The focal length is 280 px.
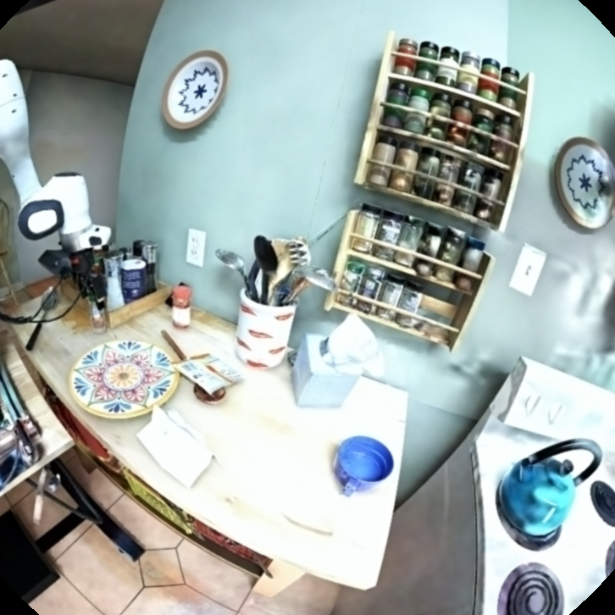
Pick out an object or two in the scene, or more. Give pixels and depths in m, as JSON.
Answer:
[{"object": "blue tissue box", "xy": [336, 362], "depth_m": 0.550}, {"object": "spice rack jar", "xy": [393, 224], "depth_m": 0.547}, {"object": "blue kettle", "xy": [531, 483], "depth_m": 0.349}, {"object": "white paper towel", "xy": [177, 451], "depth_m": 0.397}, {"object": "food packet", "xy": [213, 374], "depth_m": 0.577}, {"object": "colourful patterned plate", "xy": [105, 385], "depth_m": 0.483}]

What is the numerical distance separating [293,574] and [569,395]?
770 millimetres

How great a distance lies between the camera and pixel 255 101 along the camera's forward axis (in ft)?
1.98

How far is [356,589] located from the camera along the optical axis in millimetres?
652

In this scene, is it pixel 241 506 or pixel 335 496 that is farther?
pixel 335 496

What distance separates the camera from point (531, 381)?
46.9 centimetres

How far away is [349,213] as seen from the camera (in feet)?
1.79

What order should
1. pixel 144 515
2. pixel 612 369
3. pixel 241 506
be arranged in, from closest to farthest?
1. pixel 241 506
2. pixel 612 369
3. pixel 144 515

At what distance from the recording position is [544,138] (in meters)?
0.40

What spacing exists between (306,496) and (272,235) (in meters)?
0.61

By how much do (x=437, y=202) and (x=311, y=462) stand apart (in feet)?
1.86

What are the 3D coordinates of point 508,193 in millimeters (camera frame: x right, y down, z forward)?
(393, -220, 420)

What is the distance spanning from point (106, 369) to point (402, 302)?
697 mm

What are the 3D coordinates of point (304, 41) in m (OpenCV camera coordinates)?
(-0.005, -0.688, 0.500)

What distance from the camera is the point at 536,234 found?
48.5cm

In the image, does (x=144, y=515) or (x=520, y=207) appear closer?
(x=520, y=207)

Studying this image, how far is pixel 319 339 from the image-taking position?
0.61 metres

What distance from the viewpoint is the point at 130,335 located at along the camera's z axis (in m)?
0.67
